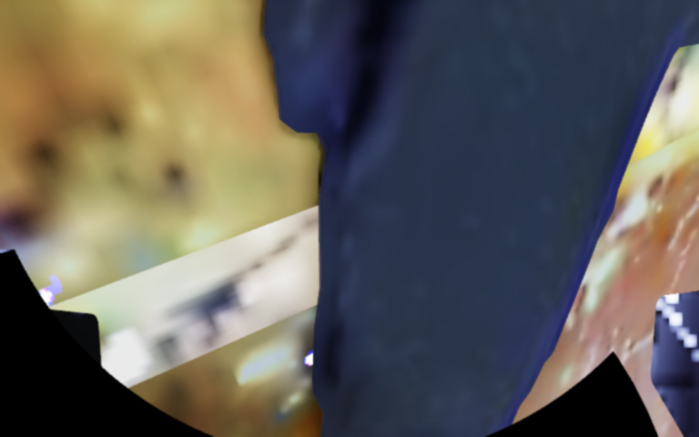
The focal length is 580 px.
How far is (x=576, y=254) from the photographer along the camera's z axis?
10.36 inches

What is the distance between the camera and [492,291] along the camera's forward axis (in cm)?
22.9

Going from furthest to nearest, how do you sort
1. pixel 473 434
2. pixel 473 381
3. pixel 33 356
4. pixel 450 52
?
pixel 473 434, pixel 473 381, pixel 450 52, pixel 33 356

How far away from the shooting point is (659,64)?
246 mm

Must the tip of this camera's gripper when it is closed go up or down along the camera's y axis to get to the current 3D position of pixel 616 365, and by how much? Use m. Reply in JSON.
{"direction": "up", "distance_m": 0.017}

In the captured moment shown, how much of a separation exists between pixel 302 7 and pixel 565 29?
0.292ft

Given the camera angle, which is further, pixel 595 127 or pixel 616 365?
pixel 595 127

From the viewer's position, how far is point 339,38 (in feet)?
0.58

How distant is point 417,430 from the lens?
24.7 centimetres

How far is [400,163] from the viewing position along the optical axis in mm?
196

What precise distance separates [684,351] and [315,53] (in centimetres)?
13.1

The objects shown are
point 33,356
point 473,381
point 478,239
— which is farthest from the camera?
point 473,381

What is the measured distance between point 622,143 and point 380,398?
0.496 feet

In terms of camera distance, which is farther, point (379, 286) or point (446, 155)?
point (379, 286)

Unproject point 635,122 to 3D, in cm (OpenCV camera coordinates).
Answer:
(12.6, -4.2, 25.7)

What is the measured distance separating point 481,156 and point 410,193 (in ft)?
0.09

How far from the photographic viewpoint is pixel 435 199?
0.20 meters

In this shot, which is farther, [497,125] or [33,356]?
[497,125]

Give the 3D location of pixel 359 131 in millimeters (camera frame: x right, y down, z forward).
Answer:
(3, -29, 194)

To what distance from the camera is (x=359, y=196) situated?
20.3cm

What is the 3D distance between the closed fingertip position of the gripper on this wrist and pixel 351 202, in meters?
0.11

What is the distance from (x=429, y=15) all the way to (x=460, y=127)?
0.04 meters

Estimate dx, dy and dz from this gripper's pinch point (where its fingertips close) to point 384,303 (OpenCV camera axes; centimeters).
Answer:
(0.9, 1.1, 12.4)

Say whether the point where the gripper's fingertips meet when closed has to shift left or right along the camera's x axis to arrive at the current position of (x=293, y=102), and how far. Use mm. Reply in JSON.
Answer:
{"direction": "left", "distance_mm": 22}

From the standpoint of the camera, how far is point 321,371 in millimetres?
237

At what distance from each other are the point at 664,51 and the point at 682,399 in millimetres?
203

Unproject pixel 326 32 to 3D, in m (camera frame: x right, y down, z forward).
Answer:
(-0.007, -0.056, 0.174)
